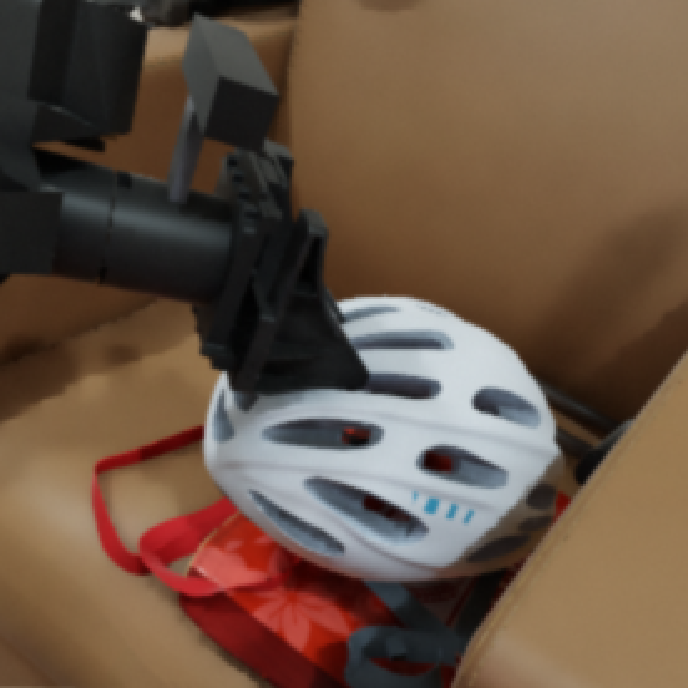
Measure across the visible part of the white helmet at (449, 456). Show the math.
True size: about 18.2 cm
Endpoints: (301, 555), (543, 395)
Apparent size = sqrt((543 - 301)^2 + (555 - 395)^2) = 290 px
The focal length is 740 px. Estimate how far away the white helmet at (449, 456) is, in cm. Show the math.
Depth = focal length * true size / apparent size = 740 * 18.2 / 290 = 46.4 cm
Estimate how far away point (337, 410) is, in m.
0.421
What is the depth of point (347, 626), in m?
0.504
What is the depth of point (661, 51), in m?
0.653
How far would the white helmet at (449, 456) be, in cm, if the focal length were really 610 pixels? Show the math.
Depth = focal length * true size / apparent size = 610 * 18.2 / 290 = 38.3 cm
